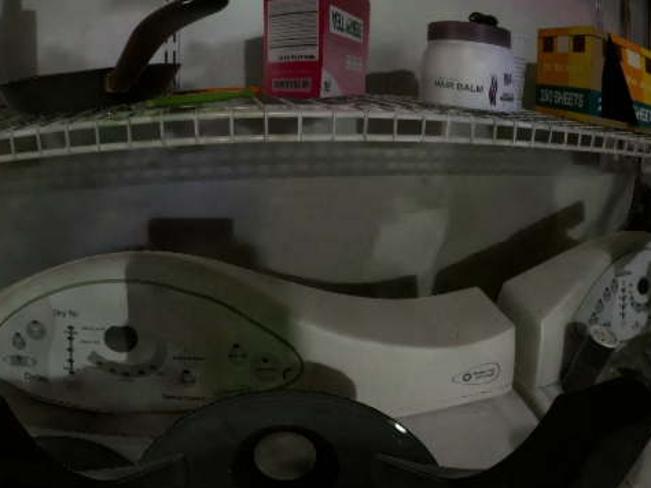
1. How far is the white jar at (478, 79) located from the dark can at (581, 377)?
About 36.0 cm
2. From this vantage point, how far off is the orange box at (595, 79)?
About 39.5 cm
3. How far is the black frying pan at (153, 84) from me, looking through this camera?
About 30.9 cm
